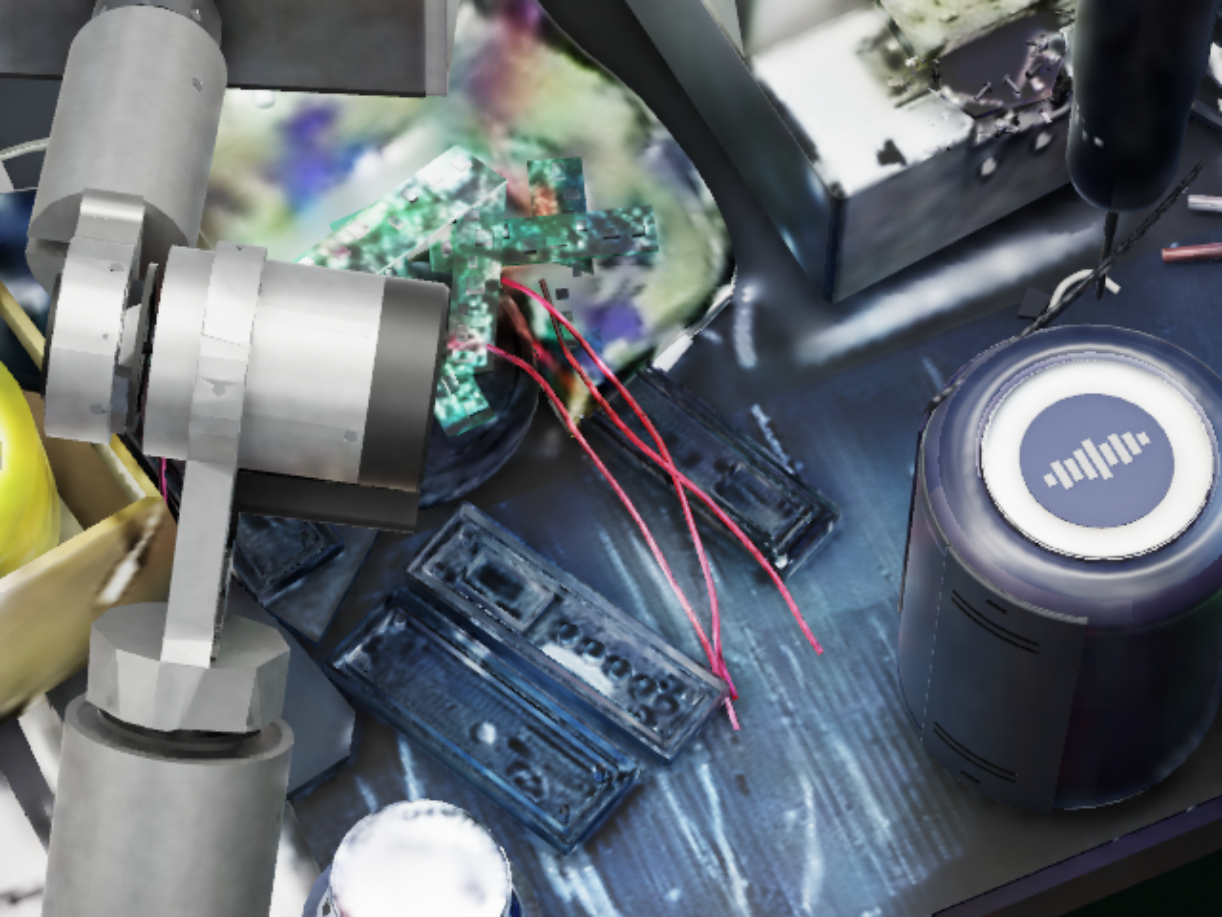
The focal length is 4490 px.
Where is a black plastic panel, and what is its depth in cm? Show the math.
Position in the image: (493, 597)
Edges: (429, 537), (702, 728)
Size in the image = sqrt((702 - 429)**2 + (728 - 537)**2) = 333 px
Real size ~ 11.9 cm
Depth = focal length * real size / size in the image = 4490 * 11.9 / 333 = 160.5 cm
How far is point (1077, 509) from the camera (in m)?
1.406
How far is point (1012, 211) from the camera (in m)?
1.621
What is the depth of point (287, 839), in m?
1.517
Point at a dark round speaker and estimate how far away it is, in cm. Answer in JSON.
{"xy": [1058, 591], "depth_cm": 139.1}
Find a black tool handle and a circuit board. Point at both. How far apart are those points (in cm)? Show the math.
Black tool handle: pixel (1112, 155), depth ~ 141.2 cm
Circuit board: pixel (566, 186), depth ~ 163.3 cm
Difference across the image ~ 17.4 cm
Depth difference = 163.3 - 141.2 = 22.1 cm
Distance = sqrt(difference across the image**2 + depth difference**2) = sqrt(17.4**2 + 22.1**2) = 28.1 cm
